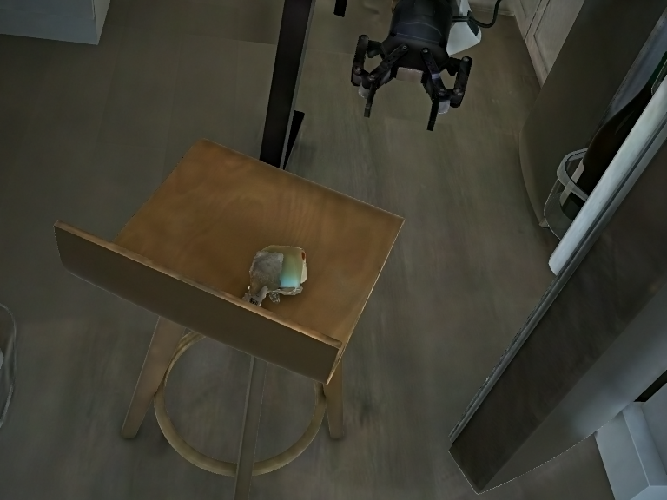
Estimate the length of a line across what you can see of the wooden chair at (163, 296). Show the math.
Actual span ≈ 36.6 cm
Edges: (59, 255), (342, 368)
Span in pixels = √((342 − 59)² + (368 − 255)²) = 305 px
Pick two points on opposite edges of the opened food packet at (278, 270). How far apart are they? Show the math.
Actual span ≈ 7.4 cm
Edges: (271, 300), (285, 245)
Span in pixels = √((285 − 271)² + (300 − 245)²) = 57 px
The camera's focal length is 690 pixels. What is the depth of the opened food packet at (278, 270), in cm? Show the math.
Depth = focal length × actual span ÷ span in pixels = 690 × 7.4 ÷ 57 = 89.6 cm
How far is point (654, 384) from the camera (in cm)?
155.0
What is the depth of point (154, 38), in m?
2.225
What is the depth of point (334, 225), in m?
1.011
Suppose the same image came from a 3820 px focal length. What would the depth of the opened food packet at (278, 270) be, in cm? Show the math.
Depth = focal length × actual span ÷ span in pixels = 3820 × 7.4 ÷ 57 = 495.9 cm
